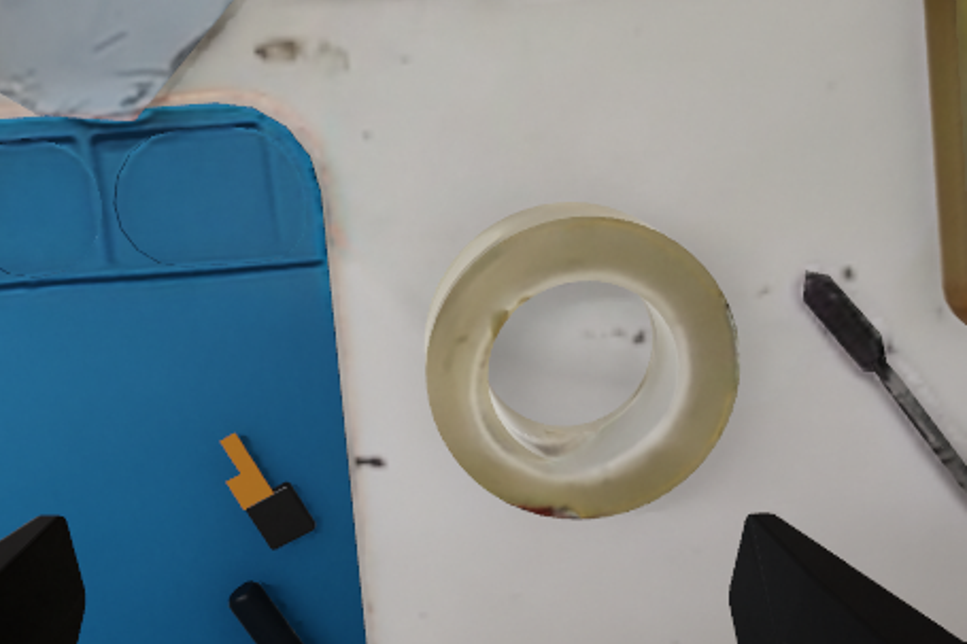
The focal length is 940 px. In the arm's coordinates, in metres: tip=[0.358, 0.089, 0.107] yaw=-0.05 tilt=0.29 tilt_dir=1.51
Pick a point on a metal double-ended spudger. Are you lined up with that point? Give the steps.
Metal double-ended spudger: pixel (857, 336)
Going straight down, the gripper lands at: (413, 336)
Gap right in the picture ≈ 0.098 m
Gap up in the picture ≈ 0.000 m
Picture right, in the arm's axes = (cos(yaw), sin(yaw)) = (cos(-0.05), sin(-0.05)) = (0.999, -0.050)
Picture up, in the arm's axes = (-sin(yaw), cos(yaw)) = (0.050, 0.999)
Move = gap right · picture right + gap up · picture up = 0.098 · (0.999, -0.050) + 0.000 · (0.050, 0.999) = (0.098, -0.005) m
Target = tip + move = (0.358, 0.089) + (0.098, -0.005) = (0.456, 0.084) m
Distance to move = √(0.098² + (-0.005)²) = 0.098 m
Lined up (within 0.02 m)? 0.098 ≥ 0.02, so no
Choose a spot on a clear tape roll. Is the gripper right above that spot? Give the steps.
Clear tape roll: pixel (583, 483)
Going straight down, the gripper lands at: (413, 336)
Gap right in the picture ≈ 0.034 m
Gap up in the picture ≈ -0.025 m
Picture right, in the arm's axes = (cos(yaw), sin(yaw)) = (cos(-0.05), sin(-0.05)) = (0.999, -0.050)
Picture up, in the arm's axes = (-sin(yaw), cos(yaw)) = (0.050, 0.999)
Move = gap right · picture right + gap up · picture up = 0.034 · (0.999, -0.050) + (-0.025) · (0.050, 0.999) = (0.033, -0.027) m
Target = tip + move = (0.358, 0.089) + (0.033, -0.027) = (0.391, 0.062) m
Distance to move = √(0.033² + (-0.027)²) = 0.043 m
Lined up (within 0.02 m)? 0.043 ≥ 0.02, so no
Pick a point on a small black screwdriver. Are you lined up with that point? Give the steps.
Small black screwdriver: pixel (273, 625)
Going straight down, the gripper lands at: (413, 336)
Gap right in the picture ≈ -0.034 m
Gap up in the picture ≈ -0.066 m
Picture right, in the arm's axes = (cos(yaw), sin(yaw)) = (cos(-0.05), sin(-0.05)) = (0.999, -0.050)
Picture up, in the arm's axes = (-sin(yaw), cos(yaw)) = (0.050, 0.999)
Move = gap right · picture right + gap up · picture up = -0.034 · (0.999, -0.050) + (-0.066) · (0.050, 0.999) = (-0.037, -0.064) m
Target = tip + move = (0.358, 0.089) + (-0.037, -0.064) = (0.321, 0.025) m
Distance to move = √((-0.037)² + (-0.064)²) = 0.074 m
Lined up (within 0.02 m)? 0.074 ≥ 0.02, so no
